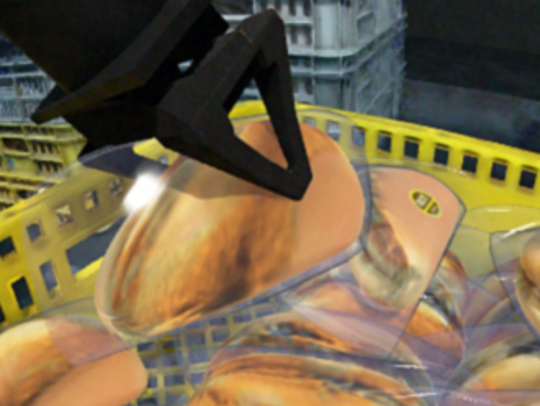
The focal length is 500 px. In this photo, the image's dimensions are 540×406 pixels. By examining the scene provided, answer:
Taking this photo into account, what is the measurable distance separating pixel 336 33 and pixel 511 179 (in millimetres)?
472

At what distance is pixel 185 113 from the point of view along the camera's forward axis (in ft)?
0.507

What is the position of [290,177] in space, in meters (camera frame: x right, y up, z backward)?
(0.009, 0.011, -0.212)

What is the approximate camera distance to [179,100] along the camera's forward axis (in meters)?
0.153

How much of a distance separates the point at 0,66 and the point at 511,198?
995mm

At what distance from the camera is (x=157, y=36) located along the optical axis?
0.143m

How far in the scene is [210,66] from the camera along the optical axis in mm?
161

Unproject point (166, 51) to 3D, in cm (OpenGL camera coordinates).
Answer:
(-3.1, 4.6, -14.4)

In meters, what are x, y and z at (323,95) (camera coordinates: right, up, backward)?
(0.089, 0.177, -0.811)

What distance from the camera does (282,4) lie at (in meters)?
0.766

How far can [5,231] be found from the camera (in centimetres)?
28.7

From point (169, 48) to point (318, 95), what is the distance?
2.267ft

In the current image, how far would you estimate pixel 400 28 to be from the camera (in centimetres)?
116.2

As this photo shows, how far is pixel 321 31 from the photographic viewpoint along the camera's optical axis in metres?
0.764

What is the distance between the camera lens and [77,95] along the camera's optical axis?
0.166 m
